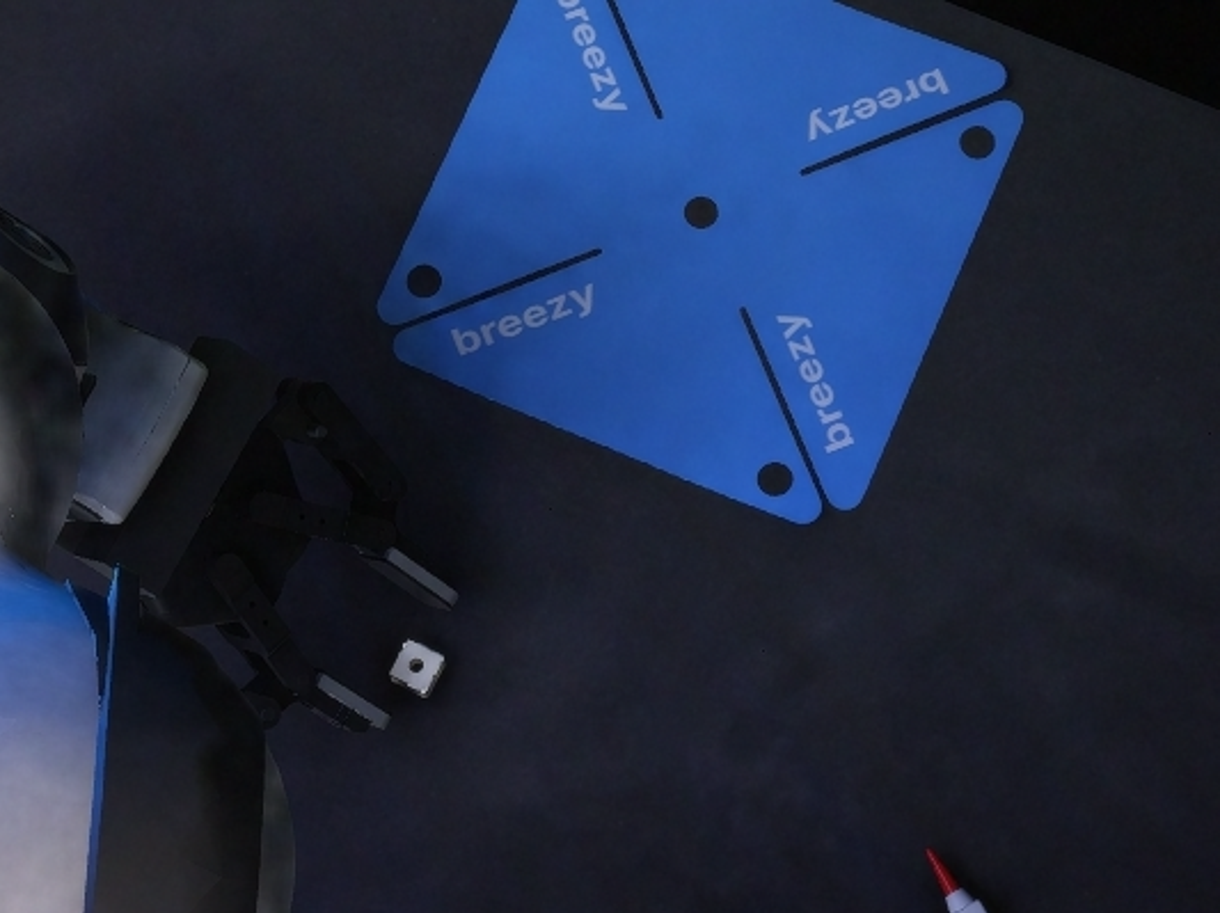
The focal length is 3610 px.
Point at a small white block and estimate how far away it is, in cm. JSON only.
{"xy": [420, 685], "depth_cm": 140.5}
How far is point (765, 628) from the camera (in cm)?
141.6
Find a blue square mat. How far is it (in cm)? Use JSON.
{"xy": [822, 83], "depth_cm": 147.2}
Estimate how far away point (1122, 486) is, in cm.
142.3
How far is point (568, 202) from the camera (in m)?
1.463
